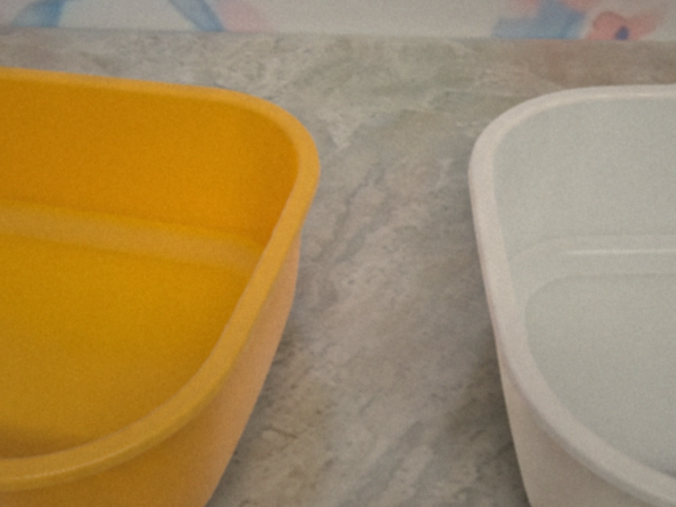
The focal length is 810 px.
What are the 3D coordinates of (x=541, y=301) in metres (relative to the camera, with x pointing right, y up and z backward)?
(0.072, -0.017, -0.293)

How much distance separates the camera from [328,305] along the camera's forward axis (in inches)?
11.76

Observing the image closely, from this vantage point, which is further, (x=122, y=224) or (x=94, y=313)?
(x=122, y=224)

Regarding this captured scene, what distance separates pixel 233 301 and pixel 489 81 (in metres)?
0.199

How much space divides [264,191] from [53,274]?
9.0cm

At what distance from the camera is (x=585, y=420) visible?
253mm

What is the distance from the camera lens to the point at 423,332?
28.8cm

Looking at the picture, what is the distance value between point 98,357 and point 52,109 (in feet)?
0.320

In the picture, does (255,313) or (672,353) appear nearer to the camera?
(255,313)

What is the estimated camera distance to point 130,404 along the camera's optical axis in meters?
0.262

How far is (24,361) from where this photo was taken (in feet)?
0.907

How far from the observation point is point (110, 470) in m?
0.181

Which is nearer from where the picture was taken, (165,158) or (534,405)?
(534,405)

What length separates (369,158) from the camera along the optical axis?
370 millimetres

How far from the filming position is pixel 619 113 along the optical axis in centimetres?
27.8

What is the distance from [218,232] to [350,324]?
0.065 meters

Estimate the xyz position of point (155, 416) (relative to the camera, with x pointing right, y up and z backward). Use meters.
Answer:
(-0.040, -0.036, -0.178)
